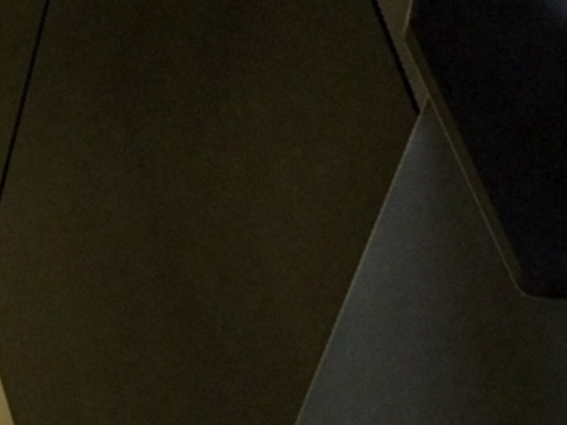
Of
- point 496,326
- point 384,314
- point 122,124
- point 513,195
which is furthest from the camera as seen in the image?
point 122,124

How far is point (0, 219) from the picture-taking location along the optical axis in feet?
5.61

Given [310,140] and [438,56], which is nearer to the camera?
[438,56]

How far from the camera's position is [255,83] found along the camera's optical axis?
133.1 cm

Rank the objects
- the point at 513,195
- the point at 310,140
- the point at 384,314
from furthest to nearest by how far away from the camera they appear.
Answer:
the point at 310,140, the point at 384,314, the point at 513,195

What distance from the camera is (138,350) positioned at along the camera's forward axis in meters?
1.52

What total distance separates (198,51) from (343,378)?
260 mm

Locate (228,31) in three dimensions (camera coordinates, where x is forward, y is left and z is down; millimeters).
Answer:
(1354, 22, -71)

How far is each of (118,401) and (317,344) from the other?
272 millimetres

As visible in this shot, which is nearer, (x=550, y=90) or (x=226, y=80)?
(x=550, y=90)

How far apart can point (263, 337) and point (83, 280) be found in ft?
0.80

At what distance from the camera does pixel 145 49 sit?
1455 millimetres

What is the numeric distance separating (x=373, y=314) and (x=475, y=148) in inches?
6.41

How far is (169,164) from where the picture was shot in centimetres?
144.4

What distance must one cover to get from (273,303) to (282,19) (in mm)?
119

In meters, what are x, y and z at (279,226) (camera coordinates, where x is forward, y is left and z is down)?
(1.326, 0.002, 0.005)

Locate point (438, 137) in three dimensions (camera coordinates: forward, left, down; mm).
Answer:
(1062, -48, -23)

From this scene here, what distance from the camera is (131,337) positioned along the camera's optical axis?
152.6 cm

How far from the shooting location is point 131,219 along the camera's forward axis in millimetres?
1504

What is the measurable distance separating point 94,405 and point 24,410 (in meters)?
0.12

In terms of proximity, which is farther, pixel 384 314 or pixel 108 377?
pixel 108 377

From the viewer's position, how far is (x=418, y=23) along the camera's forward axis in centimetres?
100.5

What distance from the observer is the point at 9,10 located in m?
1.65
